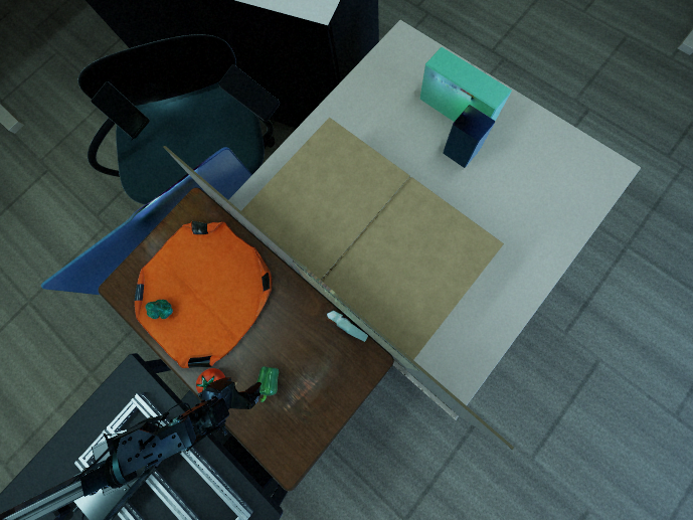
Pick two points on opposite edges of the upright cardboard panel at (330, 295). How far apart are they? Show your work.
Actual size ~ 85.3 cm
Opposite edges: (187, 172), (498, 441)
Apparent size = sqrt((498 - 187)**2 + (441 - 172)**2) = 411 px
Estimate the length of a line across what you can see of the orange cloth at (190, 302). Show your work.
Actual size ~ 30.2 cm
Opposite edges: (154, 339), (249, 245)
Apparent size = sqrt((249 - 154)**2 + (339 - 245)**2) = 134 px
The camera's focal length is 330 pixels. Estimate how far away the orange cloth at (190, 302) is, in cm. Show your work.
Depth = focal length * actual size / apparent size = 330 * 30.2 / 134 = 74.4 cm
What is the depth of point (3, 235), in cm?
170.1
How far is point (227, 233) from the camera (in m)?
0.811
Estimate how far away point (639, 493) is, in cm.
127.6
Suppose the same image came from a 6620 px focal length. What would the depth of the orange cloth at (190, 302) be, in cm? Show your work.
Depth = focal length * actual size / apparent size = 6620 * 30.2 / 134 = 1492.0 cm
